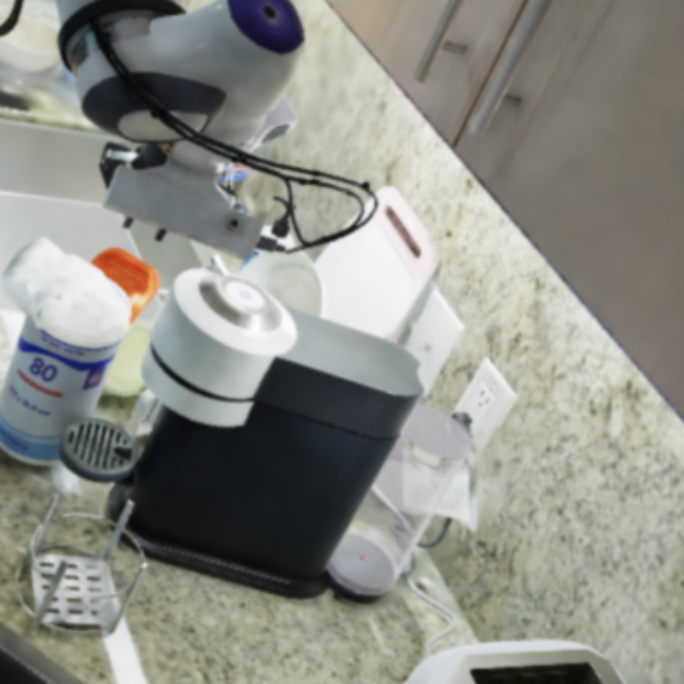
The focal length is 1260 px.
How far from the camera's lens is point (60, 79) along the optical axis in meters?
2.262

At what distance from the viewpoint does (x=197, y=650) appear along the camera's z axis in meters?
1.324

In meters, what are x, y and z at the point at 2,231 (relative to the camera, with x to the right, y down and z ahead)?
(-0.564, -0.183, 2.083)

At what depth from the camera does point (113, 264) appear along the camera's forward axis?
64.03 inches

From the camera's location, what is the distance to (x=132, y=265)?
160.8cm

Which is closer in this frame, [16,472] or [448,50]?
[448,50]

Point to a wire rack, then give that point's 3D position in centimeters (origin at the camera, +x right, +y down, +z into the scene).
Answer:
(103, 563), at (-25.3, 23.4, 135.1)

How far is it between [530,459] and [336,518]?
23.7 centimetres

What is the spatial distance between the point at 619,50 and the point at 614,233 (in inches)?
5.52

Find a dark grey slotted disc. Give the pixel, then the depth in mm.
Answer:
(100, 452), 1406 mm

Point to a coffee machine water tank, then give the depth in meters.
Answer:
[402,488], 1.384 meters

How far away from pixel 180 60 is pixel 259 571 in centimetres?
68.3

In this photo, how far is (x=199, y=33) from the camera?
937 millimetres

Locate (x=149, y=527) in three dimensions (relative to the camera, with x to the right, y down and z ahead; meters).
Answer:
(-0.212, 0.204, 1.399)

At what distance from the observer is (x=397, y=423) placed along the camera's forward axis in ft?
4.378

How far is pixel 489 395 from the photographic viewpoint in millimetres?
1505

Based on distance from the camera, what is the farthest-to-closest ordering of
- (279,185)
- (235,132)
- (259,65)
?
1. (279,185)
2. (235,132)
3. (259,65)

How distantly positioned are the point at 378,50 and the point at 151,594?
621 millimetres

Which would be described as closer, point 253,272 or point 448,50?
point 448,50

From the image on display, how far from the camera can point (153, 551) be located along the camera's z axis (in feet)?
4.570
